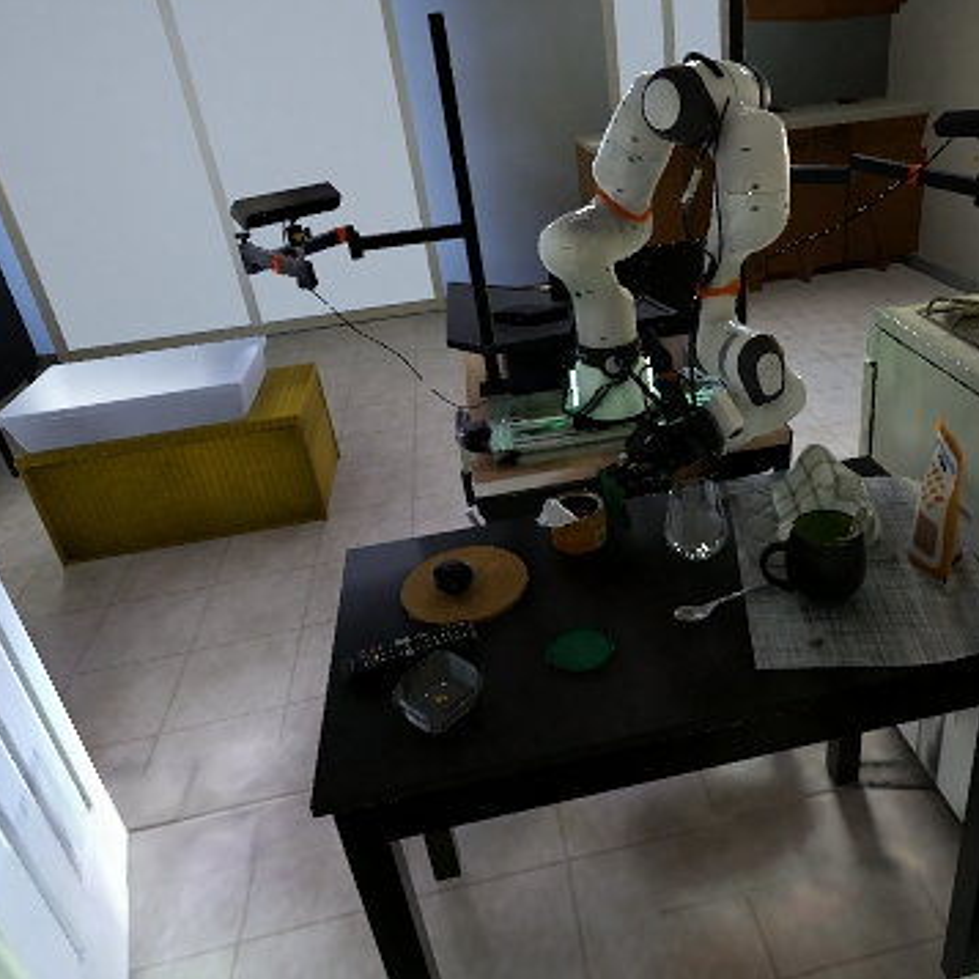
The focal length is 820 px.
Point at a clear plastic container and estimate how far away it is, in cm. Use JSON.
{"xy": [440, 678], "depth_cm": 102.7}
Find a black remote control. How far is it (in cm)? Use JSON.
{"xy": [366, 667], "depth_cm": 103.0}
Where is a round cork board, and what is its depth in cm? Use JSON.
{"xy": [484, 599], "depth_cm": 115.3}
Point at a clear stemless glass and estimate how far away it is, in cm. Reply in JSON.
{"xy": [700, 536], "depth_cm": 115.9}
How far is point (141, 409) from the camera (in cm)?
258.5
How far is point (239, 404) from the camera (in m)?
2.65
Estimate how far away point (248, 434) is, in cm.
266.6
